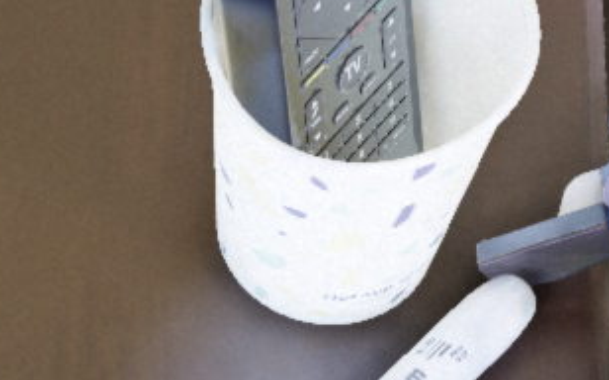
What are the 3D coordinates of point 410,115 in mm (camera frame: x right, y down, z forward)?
(28, -20, 1403)

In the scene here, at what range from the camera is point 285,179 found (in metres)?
1.333

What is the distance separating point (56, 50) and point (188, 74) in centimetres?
3.7

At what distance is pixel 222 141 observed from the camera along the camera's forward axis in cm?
135.8

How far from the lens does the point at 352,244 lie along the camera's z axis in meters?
1.362

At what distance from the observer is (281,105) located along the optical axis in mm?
1338

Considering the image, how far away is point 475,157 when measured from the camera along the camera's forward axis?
4.423ft

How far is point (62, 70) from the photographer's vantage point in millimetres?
1446

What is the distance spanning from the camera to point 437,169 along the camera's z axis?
4.365 ft

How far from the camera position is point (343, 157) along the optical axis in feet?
4.522

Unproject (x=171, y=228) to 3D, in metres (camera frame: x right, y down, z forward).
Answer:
(-0.036, 0.011, 1.425)
